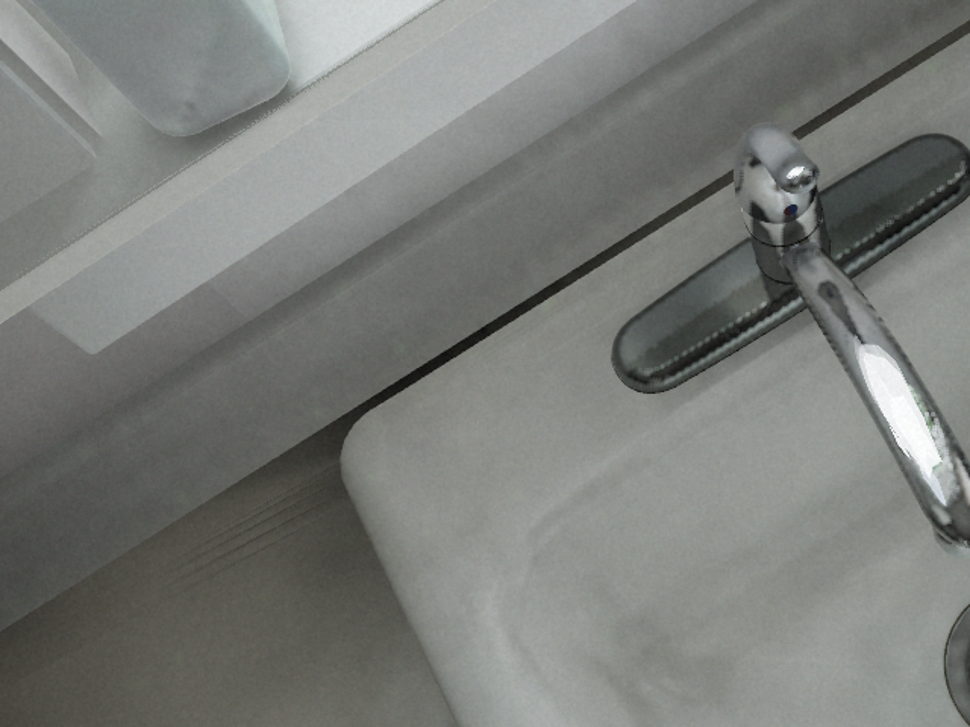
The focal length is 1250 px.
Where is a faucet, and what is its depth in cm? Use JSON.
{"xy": [688, 312], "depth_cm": 76.1}
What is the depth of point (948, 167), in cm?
75.8
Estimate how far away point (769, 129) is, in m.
0.641
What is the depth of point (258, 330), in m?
0.768
